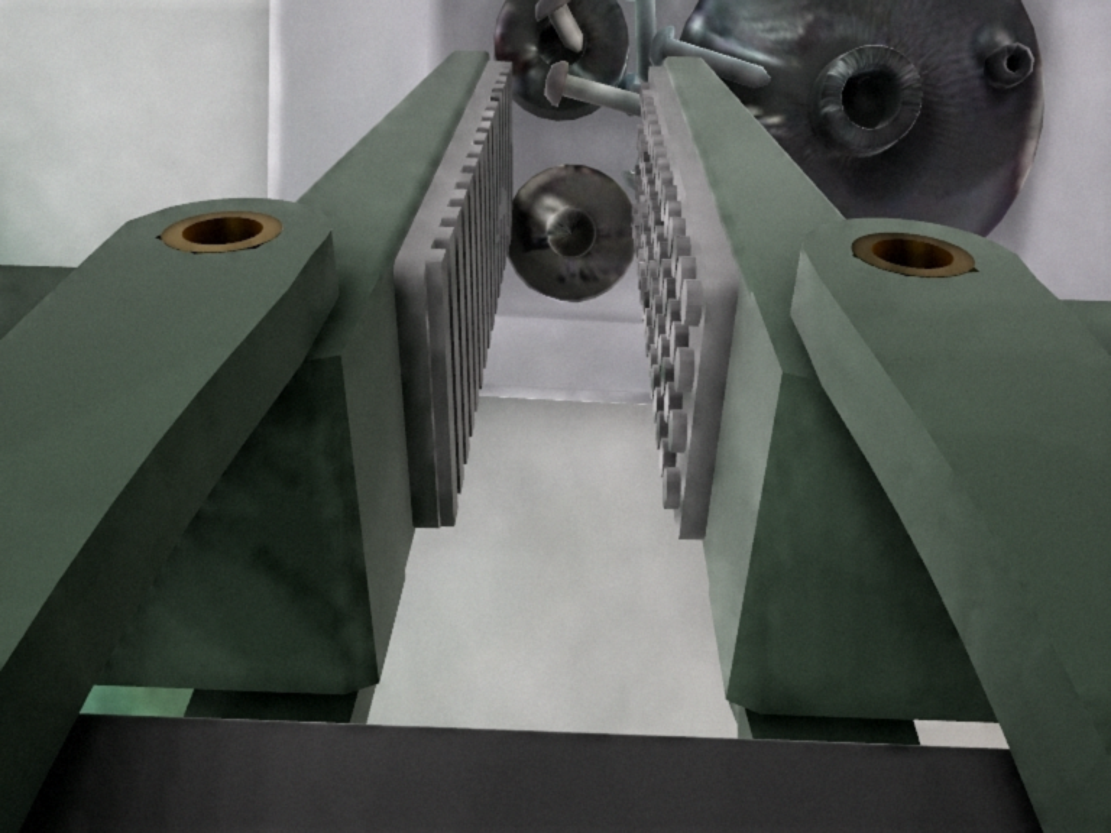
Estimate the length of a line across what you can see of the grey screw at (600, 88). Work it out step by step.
Physical size ≈ 1.2 cm
Edges: (545, 81), (636, 93)
Size in the image = √((636 - 545)² + (93 - 81)²) = 92 px
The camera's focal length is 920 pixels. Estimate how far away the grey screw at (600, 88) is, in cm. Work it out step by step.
Distance from the camera = focal length · physical size / size in the image = 920 · 1.2 / 92 = 12.0 cm
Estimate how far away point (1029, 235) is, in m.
0.129
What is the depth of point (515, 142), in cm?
13.0
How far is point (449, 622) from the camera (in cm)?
14.3
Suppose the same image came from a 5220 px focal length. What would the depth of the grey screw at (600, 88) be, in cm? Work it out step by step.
Distance from the camera = focal length · physical size / size in the image = 5220 · 1.2 / 92 = 68.1 cm
